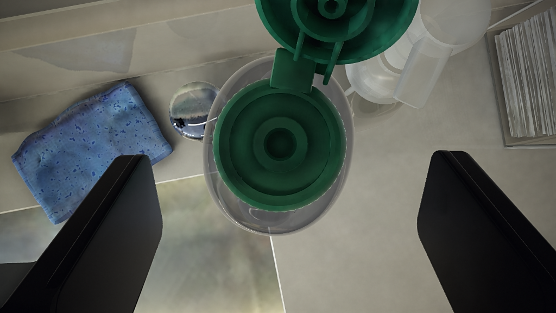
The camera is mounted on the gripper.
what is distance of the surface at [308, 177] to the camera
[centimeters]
8.2 centimeters, roughly.
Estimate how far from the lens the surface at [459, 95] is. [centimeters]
About 30.0 centimeters.
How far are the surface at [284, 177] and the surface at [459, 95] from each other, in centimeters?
Looks like 27.0 centimeters.
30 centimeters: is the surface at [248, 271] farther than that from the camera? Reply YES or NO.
YES
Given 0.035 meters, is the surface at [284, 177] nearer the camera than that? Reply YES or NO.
NO
